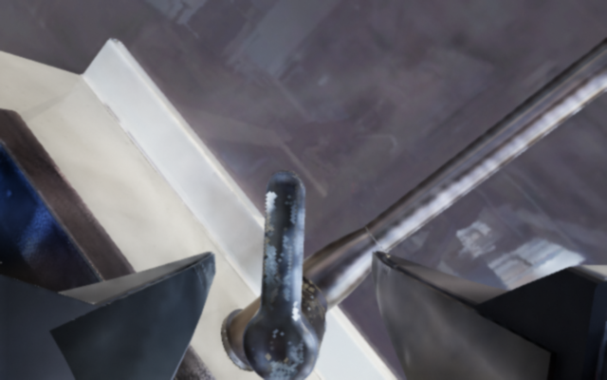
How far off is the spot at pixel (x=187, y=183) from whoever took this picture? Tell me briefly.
Looks like 302 mm.

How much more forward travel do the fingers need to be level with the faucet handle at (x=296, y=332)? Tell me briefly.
About 31 mm.

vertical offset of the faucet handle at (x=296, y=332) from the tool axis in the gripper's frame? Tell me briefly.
Move the gripper 49 mm down.

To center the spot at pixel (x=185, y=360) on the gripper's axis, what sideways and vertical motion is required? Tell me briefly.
73 mm left and 91 mm down, roughly.

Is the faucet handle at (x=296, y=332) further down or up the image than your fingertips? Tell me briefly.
The faucet handle at (x=296, y=332) is further down in the image.

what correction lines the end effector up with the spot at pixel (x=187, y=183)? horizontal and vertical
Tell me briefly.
Roughly 119 mm left and 5 mm up.

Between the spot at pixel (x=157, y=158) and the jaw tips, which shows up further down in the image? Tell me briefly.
The jaw tips are further down in the image.

